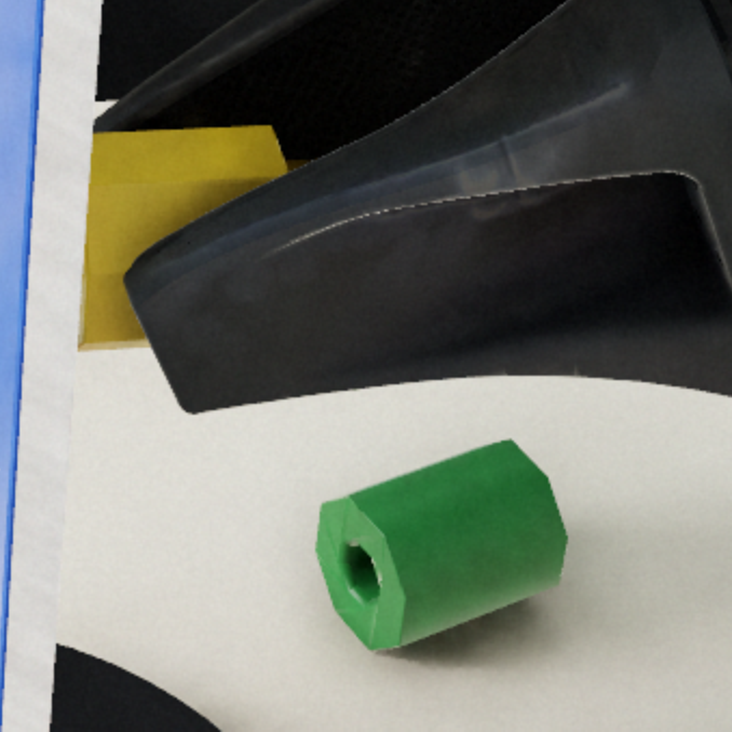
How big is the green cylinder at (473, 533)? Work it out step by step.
Physical size ~ 4.1 cm
Edge pixels: (326, 587), (556, 504)
Size in the image = sqrt((556 - 326)**2 + (587 - 504)**2) = 245 px
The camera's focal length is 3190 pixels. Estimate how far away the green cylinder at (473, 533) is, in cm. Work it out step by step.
Depth = focal length * physical size / size in the image = 3190 * 4.1 / 245 = 53.4 cm
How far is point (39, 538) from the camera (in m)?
0.272
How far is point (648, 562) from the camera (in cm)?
55.6
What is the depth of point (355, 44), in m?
0.390
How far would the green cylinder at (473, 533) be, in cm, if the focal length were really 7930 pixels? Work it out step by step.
Depth = focal length * physical size / size in the image = 7930 * 4.1 / 245 = 132.7 cm
